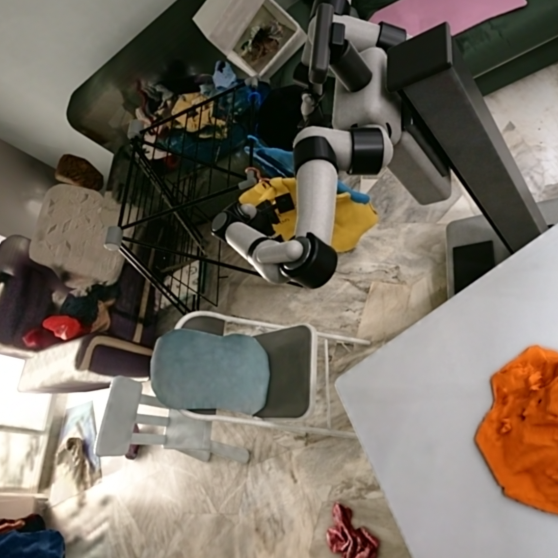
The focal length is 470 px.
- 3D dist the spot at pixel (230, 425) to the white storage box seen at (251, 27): 6.9 feet
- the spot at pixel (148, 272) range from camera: 7.6 feet
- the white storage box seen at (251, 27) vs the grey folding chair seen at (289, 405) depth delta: 2.2 feet
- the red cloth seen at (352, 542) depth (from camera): 6.1 feet
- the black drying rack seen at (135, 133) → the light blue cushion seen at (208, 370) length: 4.1 feet
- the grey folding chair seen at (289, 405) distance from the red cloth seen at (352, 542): 2.0 feet
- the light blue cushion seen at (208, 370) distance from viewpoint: 5.7 feet
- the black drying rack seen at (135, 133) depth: 7.4 feet
